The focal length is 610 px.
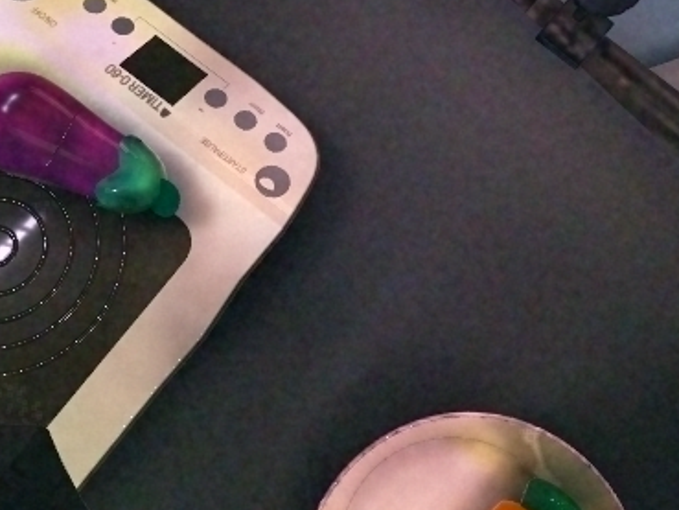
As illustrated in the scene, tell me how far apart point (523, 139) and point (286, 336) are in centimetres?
13.5

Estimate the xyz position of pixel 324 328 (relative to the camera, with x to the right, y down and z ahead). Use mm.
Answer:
(-6, 31, 255)

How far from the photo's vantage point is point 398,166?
0.263 metres

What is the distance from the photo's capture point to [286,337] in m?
0.254

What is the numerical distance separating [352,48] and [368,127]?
37 mm

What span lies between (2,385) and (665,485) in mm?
259

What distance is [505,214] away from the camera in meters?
0.262

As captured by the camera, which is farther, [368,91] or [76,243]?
[368,91]

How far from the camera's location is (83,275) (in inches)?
8.69

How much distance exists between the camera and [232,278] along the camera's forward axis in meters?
0.223

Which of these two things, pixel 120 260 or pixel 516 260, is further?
pixel 516 260

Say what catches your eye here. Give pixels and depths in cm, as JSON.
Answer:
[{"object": "purple eggplant", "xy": [115, 172], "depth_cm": 19.9}]

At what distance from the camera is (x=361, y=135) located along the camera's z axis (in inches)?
10.37

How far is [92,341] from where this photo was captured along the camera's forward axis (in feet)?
0.718

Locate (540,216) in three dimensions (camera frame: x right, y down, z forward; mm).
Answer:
(87, -17, 263)

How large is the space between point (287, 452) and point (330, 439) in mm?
18

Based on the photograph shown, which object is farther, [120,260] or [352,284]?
[352,284]

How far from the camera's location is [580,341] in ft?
0.847
